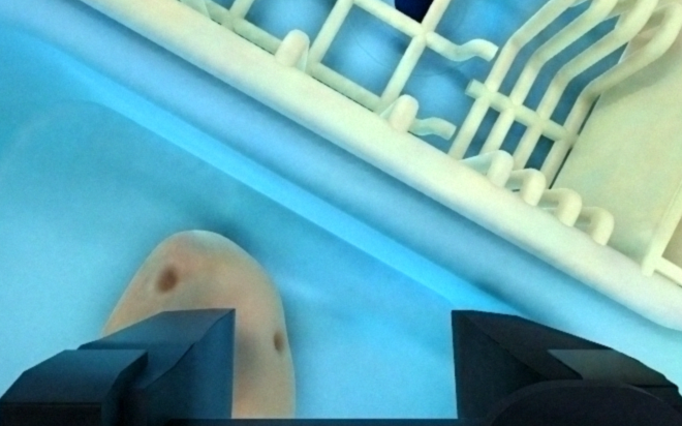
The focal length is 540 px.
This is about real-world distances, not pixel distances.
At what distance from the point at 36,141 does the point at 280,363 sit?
9.5 centimetres

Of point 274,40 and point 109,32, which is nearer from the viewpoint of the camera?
point 109,32

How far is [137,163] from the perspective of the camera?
0.512 feet

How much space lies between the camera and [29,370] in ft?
0.229

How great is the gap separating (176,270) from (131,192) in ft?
0.128

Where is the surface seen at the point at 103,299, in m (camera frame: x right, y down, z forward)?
(-0.069, 0.025, 0.155)

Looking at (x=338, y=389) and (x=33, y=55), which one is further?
(x=338, y=389)

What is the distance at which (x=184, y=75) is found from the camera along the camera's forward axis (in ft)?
0.332

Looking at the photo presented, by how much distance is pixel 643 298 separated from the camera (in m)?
0.105

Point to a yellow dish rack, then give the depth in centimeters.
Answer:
(657, 143), 11.8 centimeters

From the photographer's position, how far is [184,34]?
0.310ft

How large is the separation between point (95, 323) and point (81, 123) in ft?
0.190

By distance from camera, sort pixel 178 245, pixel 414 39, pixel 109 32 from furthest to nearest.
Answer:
pixel 414 39 → pixel 178 245 → pixel 109 32

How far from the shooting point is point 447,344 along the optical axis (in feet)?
0.548

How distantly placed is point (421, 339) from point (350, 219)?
67 mm

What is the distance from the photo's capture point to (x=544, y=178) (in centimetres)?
10.5

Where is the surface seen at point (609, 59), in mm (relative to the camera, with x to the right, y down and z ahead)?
(85, -49, 170)

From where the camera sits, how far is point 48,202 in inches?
6.02
